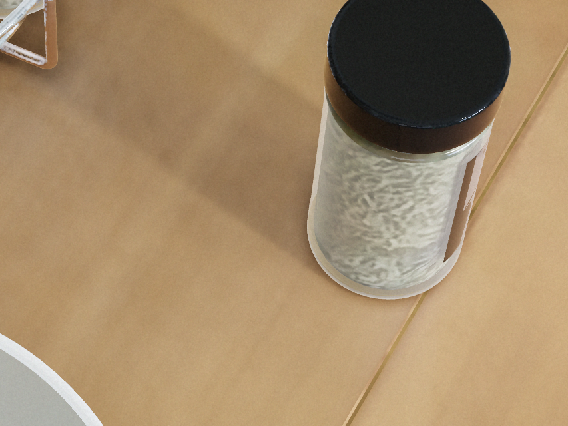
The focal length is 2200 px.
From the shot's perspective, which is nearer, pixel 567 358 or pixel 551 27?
pixel 567 358

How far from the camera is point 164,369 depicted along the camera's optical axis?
0.583 metres

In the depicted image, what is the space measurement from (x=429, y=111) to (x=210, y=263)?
0.338 ft

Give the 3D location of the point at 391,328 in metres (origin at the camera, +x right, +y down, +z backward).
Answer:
(0.029, 0.031, -0.593)

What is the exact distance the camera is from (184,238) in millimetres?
604

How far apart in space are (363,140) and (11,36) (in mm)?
143

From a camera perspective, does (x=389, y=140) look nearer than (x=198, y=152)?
Yes

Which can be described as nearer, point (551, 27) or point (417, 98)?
point (417, 98)

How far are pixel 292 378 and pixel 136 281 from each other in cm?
5.1

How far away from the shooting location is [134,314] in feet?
1.939

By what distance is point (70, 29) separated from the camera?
63.7 cm

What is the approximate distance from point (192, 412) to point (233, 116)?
0.093 metres

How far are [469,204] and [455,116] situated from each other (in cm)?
5.5

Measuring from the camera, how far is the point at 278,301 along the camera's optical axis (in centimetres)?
59.6

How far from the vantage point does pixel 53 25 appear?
59.6cm

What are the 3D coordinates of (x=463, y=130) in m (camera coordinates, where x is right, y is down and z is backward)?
(0.043, -0.020, -0.525)

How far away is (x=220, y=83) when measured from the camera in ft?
2.067

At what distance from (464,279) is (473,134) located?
0.082 meters

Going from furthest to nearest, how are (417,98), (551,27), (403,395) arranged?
1. (551,27)
2. (403,395)
3. (417,98)

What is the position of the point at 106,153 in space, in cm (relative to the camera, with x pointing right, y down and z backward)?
(-4.9, -1.7, -61.6)

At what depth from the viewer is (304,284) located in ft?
1.964

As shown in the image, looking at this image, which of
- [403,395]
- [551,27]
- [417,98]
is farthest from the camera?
[551,27]

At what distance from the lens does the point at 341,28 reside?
532mm
